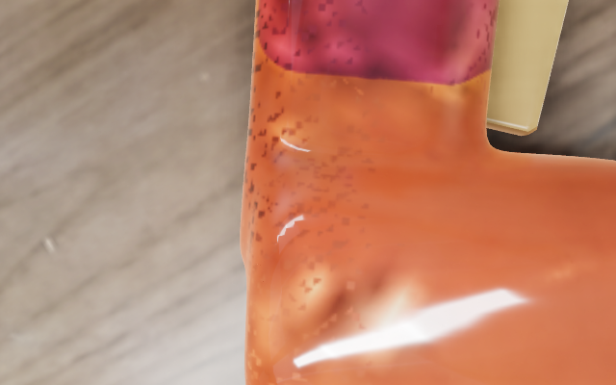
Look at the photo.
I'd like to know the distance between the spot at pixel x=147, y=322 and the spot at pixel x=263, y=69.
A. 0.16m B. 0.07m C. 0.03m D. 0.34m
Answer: B
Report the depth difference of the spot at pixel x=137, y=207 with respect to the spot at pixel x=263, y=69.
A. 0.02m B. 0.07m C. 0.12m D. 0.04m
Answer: D
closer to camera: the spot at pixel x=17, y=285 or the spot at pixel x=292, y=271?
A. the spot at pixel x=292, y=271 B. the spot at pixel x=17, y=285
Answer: A
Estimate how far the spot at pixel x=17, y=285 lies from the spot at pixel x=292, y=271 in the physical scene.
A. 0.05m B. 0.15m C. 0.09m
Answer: C
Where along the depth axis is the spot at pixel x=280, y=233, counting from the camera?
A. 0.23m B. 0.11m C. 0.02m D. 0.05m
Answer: B
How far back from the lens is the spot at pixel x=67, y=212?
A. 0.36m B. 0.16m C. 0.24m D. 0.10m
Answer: B
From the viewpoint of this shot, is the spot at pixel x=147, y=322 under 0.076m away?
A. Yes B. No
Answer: B
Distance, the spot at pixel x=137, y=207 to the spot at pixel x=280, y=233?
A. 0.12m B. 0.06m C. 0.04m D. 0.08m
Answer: B
